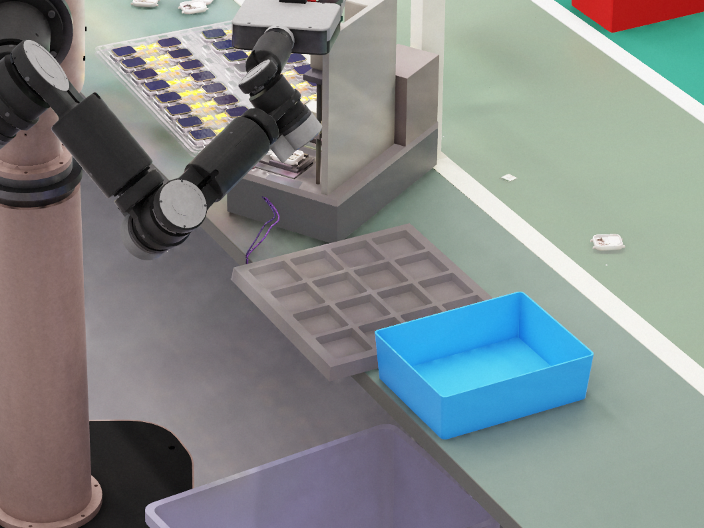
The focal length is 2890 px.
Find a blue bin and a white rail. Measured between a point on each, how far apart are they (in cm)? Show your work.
Blue bin: pixel (519, 350), depth ≈ 424.2 cm
White rail: pixel (669, 350), depth ≈ 424.5 cm
Offset in the image plane ≈ 22.0 cm
Depth offset = 424.5 − 424.2 = 0.3 cm
Total distance = √(offset in the image plane² + depth offset²) = √(22.0² + 0.3²) = 22.0 cm
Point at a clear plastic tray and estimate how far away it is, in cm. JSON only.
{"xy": [219, 63], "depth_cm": 505.3}
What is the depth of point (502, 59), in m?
5.101
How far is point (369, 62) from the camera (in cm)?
449.2
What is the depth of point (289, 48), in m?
4.122
